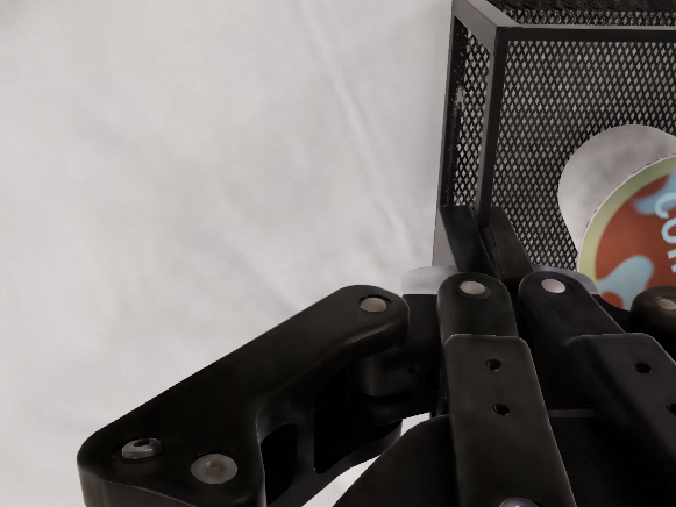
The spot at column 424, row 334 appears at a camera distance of 0.123 m.
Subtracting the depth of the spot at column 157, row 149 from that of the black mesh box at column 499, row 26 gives -0.073 m.
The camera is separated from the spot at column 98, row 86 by 0.202 m.
